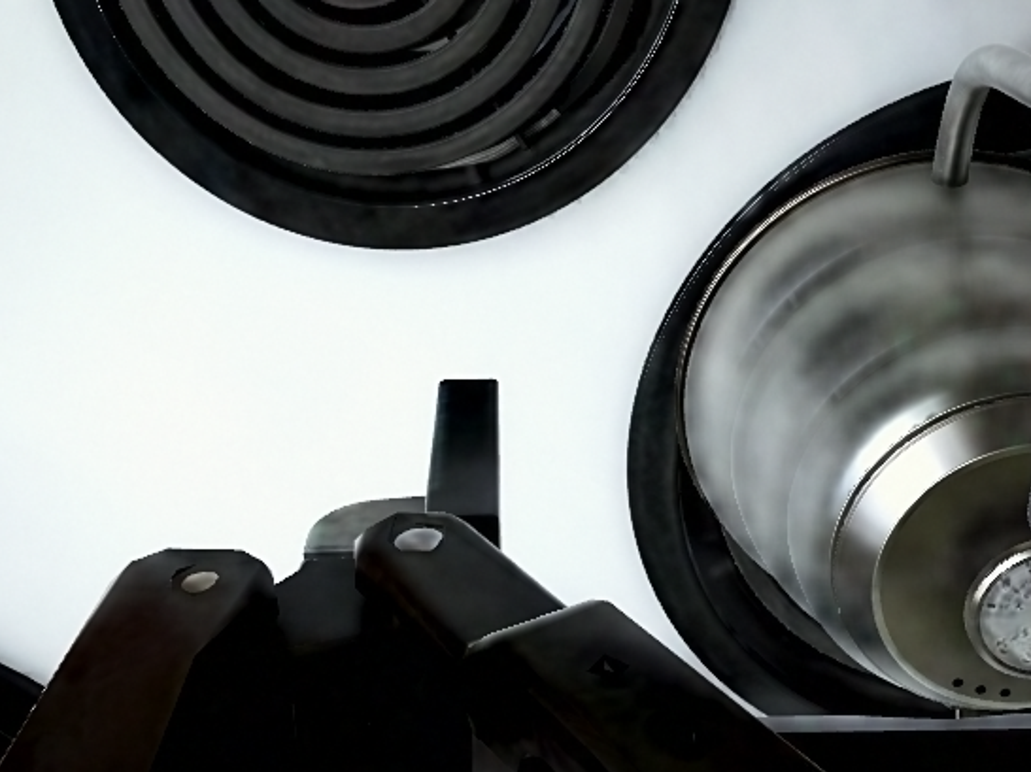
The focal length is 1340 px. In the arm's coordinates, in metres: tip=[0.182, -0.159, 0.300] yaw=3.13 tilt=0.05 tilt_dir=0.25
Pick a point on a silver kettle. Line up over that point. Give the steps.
Silver kettle: at (784, 357)
Where the gripper would land: (645, 78)
Gap right in the image ≈ 0.035 m
Gap up in the image ≈ -0.061 m
Image right, in the arm's axes = (cos(yaw), sin(yaw)) = (cos(3.13), sin(3.13)) = (-1.000, 0.012)
Image up, in the arm's axes = (-sin(yaw), cos(yaw)) = (-0.012, -1.000)
Move = gap right × image right + gap up × image up = 0.035 × (-1.000, 0.012) + (-0.061) × (-0.012, -1.000) = (-0.034, 0.061) m
Target = tip + move = (0.182, -0.159) + (-0.034, 0.061) = (0.148, -0.098) m
Length of the move = √((-0.034)² + 0.061²) = 0.070 m
Lined up to begin with (within 0.02 m)? 0.070 ≥ 0.02, so no
